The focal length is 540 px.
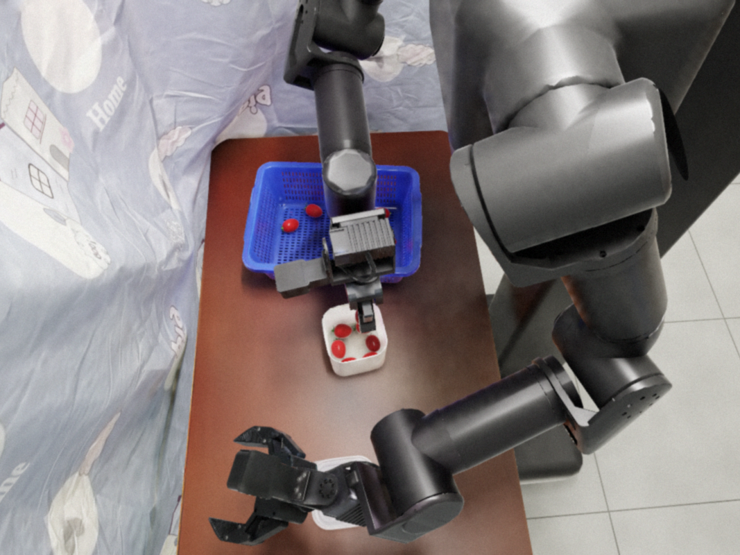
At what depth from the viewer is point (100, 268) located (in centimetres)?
64.3

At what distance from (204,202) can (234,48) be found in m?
0.49

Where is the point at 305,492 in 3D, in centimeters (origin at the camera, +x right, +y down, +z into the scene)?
(-7.5, 25.3, 63.9)

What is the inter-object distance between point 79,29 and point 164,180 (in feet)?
1.01

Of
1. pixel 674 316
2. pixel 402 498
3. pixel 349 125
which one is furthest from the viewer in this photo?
pixel 674 316

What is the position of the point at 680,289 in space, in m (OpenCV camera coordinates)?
(1.158, 0.045, 1.961)

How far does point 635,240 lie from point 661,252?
50.1cm

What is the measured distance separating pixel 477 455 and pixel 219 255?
77.5 cm

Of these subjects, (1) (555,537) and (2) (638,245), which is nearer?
(2) (638,245)

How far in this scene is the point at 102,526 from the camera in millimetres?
820

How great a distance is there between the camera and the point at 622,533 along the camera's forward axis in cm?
157.8

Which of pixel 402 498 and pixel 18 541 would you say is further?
pixel 18 541

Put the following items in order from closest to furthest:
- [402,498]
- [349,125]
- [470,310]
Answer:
[402,498], [349,125], [470,310]

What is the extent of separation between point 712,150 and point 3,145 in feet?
2.65

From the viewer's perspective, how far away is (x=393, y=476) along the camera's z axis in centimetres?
60.4

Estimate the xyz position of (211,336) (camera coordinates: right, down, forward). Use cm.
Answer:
(-31.8, 11.8, 110.0)

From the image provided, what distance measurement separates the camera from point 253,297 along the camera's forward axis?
3.738 feet

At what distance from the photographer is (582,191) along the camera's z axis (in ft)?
1.12

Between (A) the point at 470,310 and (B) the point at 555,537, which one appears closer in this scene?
(A) the point at 470,310

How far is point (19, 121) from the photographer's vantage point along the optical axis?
0.66 meters

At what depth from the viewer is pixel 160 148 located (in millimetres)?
1065

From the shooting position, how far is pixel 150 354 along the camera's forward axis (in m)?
0.89

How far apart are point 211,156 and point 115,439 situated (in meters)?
0.71
